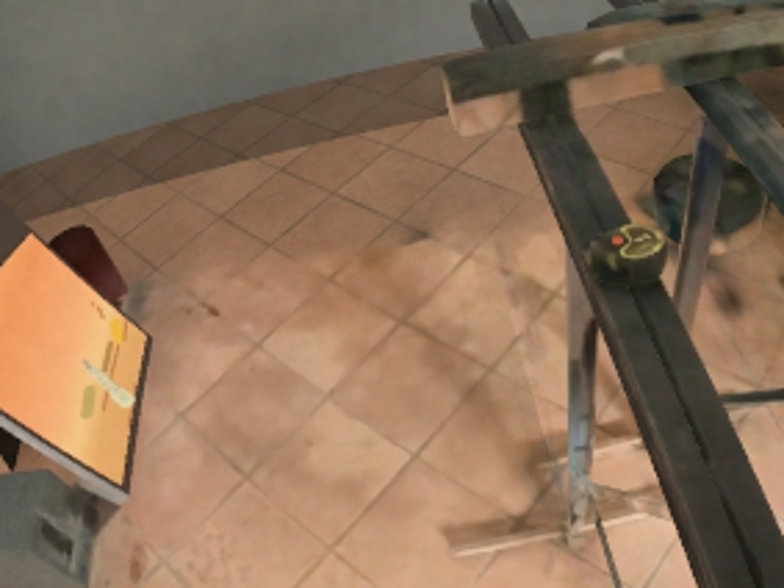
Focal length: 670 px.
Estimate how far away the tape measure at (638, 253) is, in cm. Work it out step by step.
Physical size: about 7.2 cm
Edges: (590, 253), (667, 253)
Size in pixels = 667 - 590 = 77 px
Distance = focal length * physical size / size in pixels = 670 * 7.2 / 77 = 62.6 cm
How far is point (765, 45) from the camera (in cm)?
84.4
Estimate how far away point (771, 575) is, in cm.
41.3
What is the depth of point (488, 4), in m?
1.139
